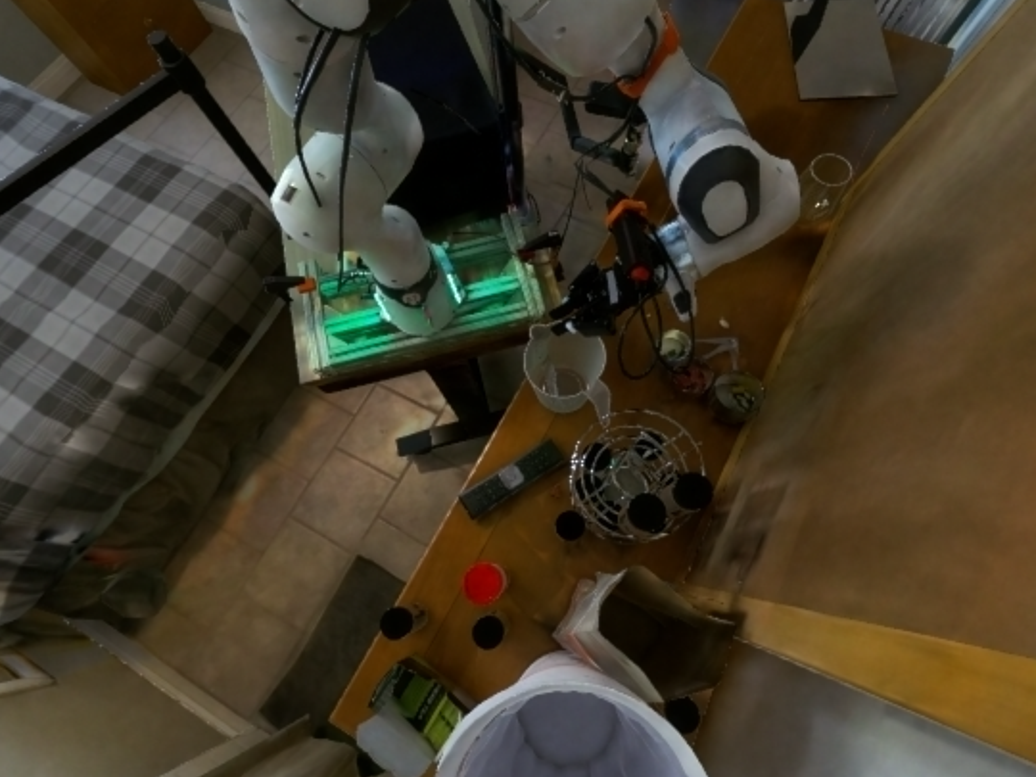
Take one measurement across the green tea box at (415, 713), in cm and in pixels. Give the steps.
Actual span ~ 15.7 cm
Edge pixels: (378, 764), (444, 675)
Span in the image = sqrt((444 - 378)**2 + (764 - 675)**2) = 111 px
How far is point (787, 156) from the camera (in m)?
0.912
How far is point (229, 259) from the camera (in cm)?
124.1
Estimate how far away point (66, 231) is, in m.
1.228
